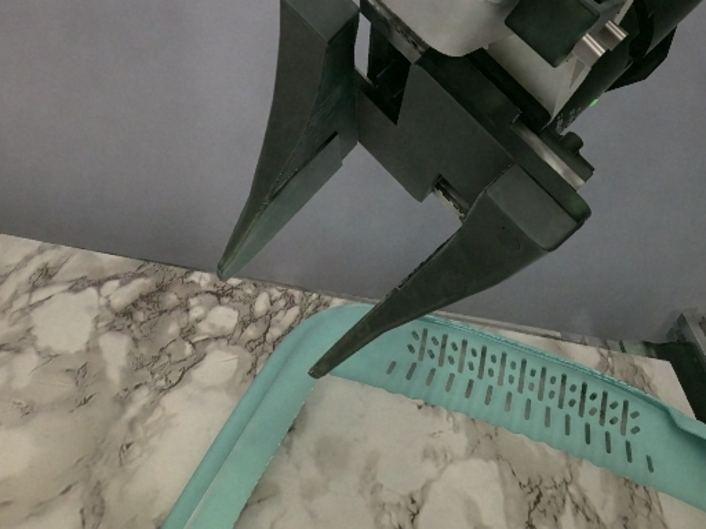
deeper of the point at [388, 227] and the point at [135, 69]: the point at [388, 227]
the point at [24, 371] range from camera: 349 mm
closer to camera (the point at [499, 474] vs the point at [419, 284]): the point at [419, 284]
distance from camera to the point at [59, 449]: 315 mm
